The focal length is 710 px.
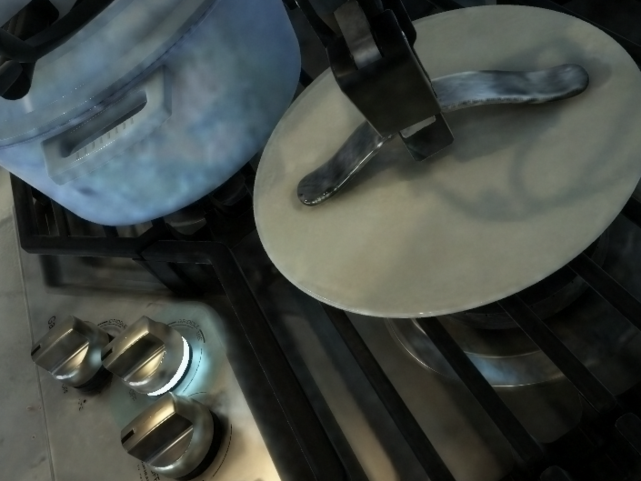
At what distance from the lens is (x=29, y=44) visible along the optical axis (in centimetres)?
14.5

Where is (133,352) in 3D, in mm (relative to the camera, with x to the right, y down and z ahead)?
(-109, 65, 415)

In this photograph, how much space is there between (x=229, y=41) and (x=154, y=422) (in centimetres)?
21.9

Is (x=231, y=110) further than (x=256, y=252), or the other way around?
(x=256, y=252)

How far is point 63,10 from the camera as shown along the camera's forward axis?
20.5cm

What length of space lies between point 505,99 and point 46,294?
0.395m

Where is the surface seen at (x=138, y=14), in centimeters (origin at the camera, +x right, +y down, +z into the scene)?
(-9.9, -12.3, 38.9)

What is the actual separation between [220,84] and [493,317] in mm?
207

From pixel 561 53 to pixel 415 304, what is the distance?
15.4 centimetres

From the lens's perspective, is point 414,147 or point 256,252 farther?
point 256,252

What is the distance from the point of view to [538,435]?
1.147ft

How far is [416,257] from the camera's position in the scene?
32.3 centimetres

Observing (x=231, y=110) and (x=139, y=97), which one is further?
(x=231, y=110)

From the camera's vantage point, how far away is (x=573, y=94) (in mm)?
338

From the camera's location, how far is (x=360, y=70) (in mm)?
245

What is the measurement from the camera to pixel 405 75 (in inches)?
9.99

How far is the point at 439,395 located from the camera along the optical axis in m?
0.386

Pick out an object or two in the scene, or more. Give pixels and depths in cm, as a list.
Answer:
- hob grate (591, 397): 28.4 cm
- dutch oven (135, 133): 36.8 cm
- stove knob (160, 445): 37.6 cm
